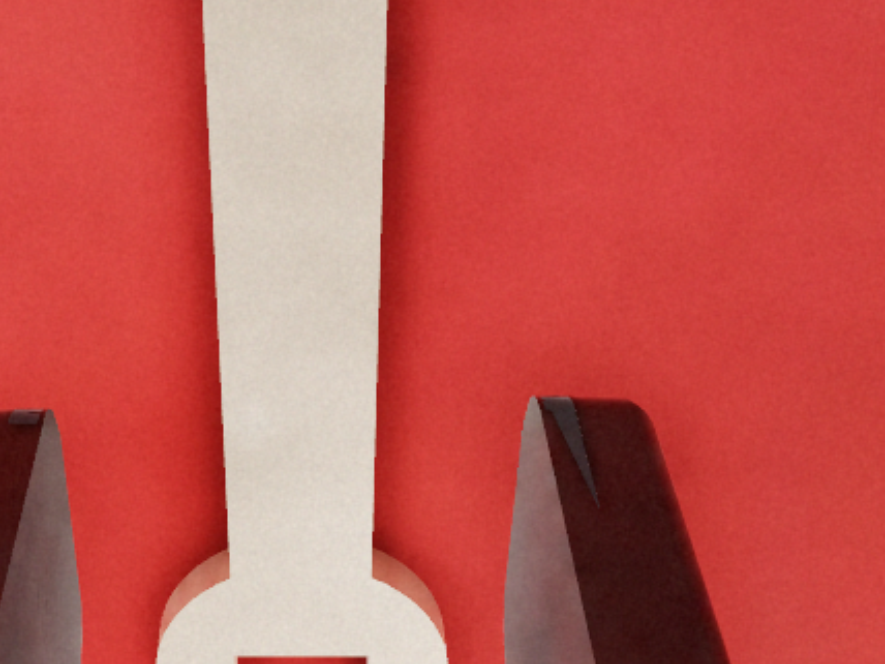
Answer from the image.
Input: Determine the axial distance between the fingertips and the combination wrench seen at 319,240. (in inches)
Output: 0.6 in
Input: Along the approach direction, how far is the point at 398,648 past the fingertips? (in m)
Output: 0.015 m
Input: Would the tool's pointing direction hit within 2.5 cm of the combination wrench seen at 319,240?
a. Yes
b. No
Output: a. Yes
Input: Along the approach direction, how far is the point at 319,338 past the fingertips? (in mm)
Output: 15 mm
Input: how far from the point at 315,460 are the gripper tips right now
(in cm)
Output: 1.7 cm
